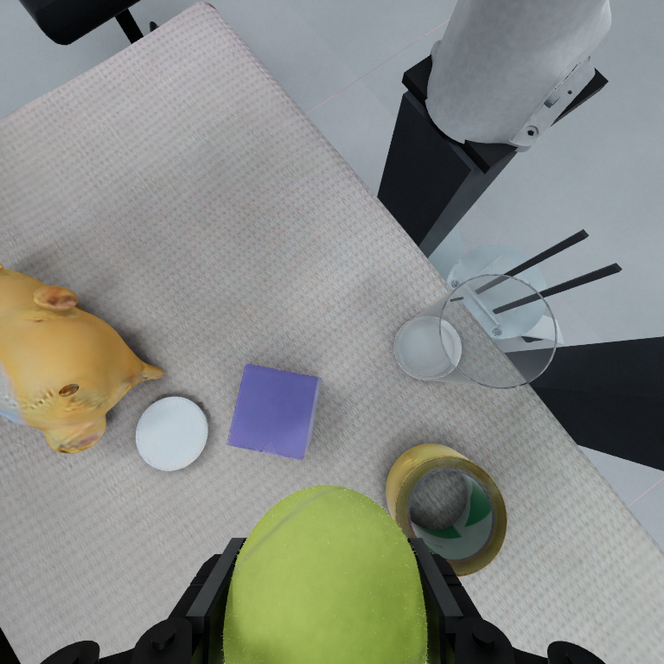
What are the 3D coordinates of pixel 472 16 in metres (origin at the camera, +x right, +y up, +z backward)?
(0.137, 0.308, -0.273)

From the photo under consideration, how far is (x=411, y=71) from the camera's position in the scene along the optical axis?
36.4 cm

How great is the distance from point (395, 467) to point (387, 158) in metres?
0.48

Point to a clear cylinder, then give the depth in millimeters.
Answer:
[476,324], 271 millimeters

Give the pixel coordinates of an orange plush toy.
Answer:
(70,373)

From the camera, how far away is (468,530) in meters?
0.28

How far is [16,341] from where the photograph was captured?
0.23 metres

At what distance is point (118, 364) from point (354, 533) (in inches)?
11.22

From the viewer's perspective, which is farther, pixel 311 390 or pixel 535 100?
pixel 535 100

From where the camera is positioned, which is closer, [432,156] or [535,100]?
[535,100]

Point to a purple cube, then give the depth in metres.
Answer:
[282, 429], 0.247 metres

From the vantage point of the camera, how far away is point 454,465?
26.4 cm

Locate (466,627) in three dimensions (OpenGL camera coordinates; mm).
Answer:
(33, -73, -69)

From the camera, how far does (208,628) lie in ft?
0.24

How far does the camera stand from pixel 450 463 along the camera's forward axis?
264 millimetres

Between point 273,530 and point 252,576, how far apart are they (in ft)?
0.04

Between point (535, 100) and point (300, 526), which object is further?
point (535, 100)

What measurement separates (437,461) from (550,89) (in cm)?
39.4

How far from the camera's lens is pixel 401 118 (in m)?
0.40

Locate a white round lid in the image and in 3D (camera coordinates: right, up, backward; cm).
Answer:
[160,438], at (-18.5, -11.5, -30.0)

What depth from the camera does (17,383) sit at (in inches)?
8.81
